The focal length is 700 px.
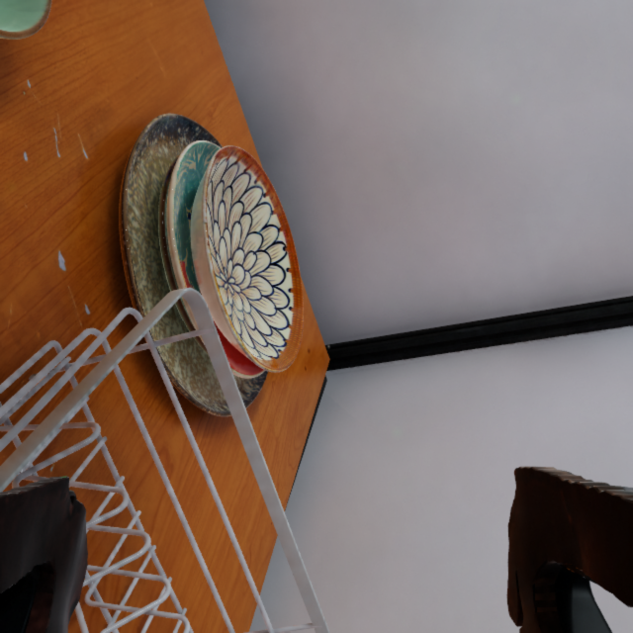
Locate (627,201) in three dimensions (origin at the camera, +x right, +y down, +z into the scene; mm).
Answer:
(385, -143, 872)

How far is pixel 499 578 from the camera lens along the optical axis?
2.102 ft

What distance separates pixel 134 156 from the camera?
0.54 metres

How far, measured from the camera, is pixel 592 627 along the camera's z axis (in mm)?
75

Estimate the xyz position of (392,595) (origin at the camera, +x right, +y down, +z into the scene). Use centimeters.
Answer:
(7.1, 26.1, 65.9)

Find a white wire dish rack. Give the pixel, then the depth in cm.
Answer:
[10, 468], 24.9 cm

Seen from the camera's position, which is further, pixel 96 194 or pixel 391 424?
pixel 391 424

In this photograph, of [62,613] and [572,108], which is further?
[572,108]

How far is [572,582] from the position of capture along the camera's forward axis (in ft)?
0.26

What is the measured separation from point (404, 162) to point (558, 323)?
298mm

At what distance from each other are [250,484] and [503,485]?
26.6cm

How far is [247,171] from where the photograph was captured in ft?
2.17

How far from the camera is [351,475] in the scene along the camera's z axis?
2.720 feet

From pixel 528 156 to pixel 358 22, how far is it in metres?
0.26

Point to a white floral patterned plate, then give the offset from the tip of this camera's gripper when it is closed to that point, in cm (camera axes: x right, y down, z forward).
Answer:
[266, 326], offset (-4.6, -1.7, 58.7)

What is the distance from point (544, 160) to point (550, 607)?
2.828ft

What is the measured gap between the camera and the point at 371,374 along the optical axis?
3.318ft

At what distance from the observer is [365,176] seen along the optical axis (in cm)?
92.3

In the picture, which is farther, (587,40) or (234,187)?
(587,40)
